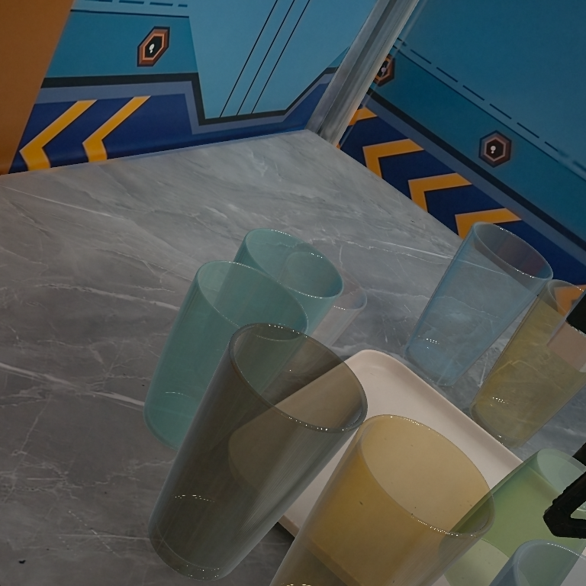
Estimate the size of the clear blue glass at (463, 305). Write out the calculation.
True span: about 15.5 cm
Edges: (411, 365), (523, 239)
Span in pixels = sqrt((523 - 411)^2 + (365 - 239)^2) = 169 px
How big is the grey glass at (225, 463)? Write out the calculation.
True span: about 15.4 cm
Edges: (153, 548), (325, 346)
Span in pixels = sqrt((325 - 153)^2 + (548 - 346)^2) = 265 px
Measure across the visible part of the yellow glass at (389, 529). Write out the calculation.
True span: about 7.7 cm
Edges: (322, 490), (452, 566)
Span in pixels = sqrt((452 - 322)^2 + (566 - 490)^2) = 151 px
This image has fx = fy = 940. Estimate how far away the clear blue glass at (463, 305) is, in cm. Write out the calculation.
Distance = focal length * true span / span in pixels = 940 * 15.5 / 169 = 86.2 cm
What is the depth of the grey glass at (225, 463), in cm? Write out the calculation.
Distance = focal length * true span / span in pixels = 940 * 15.4 / 265 = 54.6 cm
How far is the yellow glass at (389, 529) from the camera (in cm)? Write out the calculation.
Distance = focal length * true span / span in pixels = 940 * 7.7 / 151 = 47.9 cm
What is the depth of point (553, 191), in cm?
122.0
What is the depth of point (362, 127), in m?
1.33
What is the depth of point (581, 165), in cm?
119.6
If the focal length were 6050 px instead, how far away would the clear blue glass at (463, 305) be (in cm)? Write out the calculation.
Distance = focal length * true span / span in pixels = 6050 * 15.5 / 169 = 554.9 cm
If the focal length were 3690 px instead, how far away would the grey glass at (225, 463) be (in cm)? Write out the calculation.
Distance = focal length * true span / span in pixels = 3690 * 15.4 / 265 = 214.4 cm
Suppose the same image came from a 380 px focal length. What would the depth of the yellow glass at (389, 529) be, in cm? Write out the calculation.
Distance = focal length * true span / span in pixels = 380 * 7.7 / 151 = 19.4 cm
